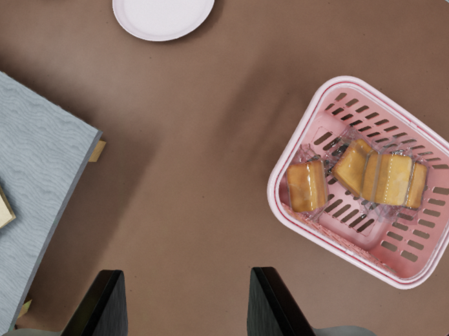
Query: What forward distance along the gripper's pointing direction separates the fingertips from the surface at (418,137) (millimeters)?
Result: approx. 293mm
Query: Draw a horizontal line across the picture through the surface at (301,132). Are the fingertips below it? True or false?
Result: true
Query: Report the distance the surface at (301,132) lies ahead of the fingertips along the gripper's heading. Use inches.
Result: approx. 11.6in
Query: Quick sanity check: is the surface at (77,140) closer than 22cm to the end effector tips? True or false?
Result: false
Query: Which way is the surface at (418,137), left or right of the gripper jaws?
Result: right
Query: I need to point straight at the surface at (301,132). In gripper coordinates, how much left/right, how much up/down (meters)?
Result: 0.135m to the right, 0.040m up
